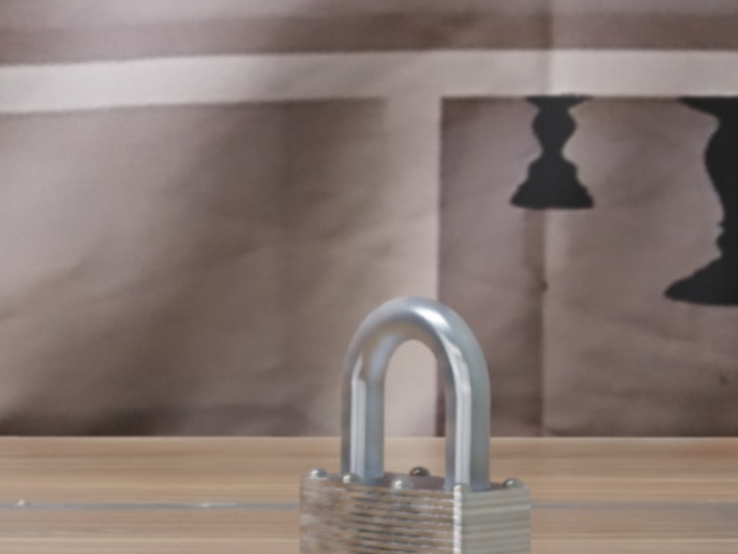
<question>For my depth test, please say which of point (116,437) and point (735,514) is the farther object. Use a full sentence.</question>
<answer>When point (116,437) and point (735,514) are compared by camera distance, the farther is point (116,437).</answer>
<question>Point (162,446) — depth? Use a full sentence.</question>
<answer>By my estimate, point (162,446) is 1.288 meters from the camera.</answer>
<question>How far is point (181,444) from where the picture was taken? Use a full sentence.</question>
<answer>Point (181,444) has a depth from the camera of 1.294 meters.</answer>
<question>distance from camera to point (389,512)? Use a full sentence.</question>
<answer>The camera is separated from point (389,512) by 0.728 meters.</answer>
